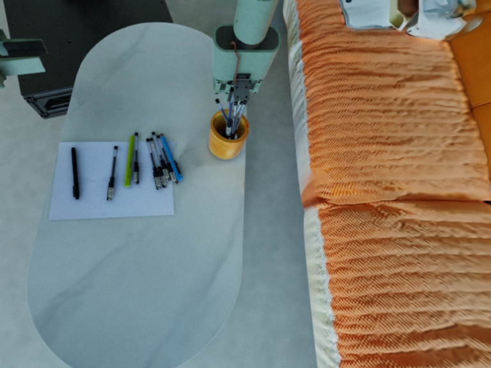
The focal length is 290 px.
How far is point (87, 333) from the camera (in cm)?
64.5
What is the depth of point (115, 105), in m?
0.830
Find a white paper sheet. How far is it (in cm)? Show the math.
Pixel: (94, 180)
Edge pixels: (108, 141), (111, 217)
Size in the image = √((111 − 108)² + (217 − 141)²) = 76 px
Physical size ≈ 20.7 cm
Distance from the camera = focal length × physical size ÷ size in the image = 290 × 20.7 ÷ 76 = 79.0 cm
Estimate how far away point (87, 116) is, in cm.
80.8
